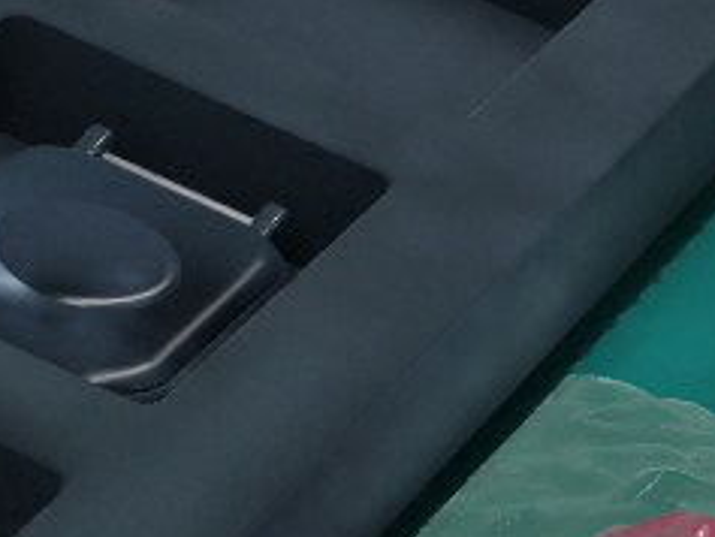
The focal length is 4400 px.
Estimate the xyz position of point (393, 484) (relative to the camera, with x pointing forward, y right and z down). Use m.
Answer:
(0.513, 0.004, 0.025)

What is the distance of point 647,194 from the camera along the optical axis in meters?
0.573

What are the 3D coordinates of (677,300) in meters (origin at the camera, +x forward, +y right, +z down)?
(0.582, 0.042, 0.004)

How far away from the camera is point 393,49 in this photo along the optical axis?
596 mm

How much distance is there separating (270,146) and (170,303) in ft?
0.128

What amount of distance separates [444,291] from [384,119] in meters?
0.038

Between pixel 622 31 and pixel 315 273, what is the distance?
85mm

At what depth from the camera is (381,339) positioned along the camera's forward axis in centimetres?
49.9

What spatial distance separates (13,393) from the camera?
1.553ft

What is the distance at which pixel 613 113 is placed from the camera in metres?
0.557

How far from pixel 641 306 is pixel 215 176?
0.223 feet

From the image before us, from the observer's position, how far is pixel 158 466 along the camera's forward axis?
1.536ft

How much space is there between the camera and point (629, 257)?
58.1cm

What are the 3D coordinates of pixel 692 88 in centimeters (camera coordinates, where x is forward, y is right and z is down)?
(56.9, 4.3, -2.3)

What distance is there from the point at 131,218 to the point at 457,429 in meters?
0.048

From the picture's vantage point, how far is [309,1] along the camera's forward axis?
0.602 metres

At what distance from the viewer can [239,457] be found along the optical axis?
18.63 inches
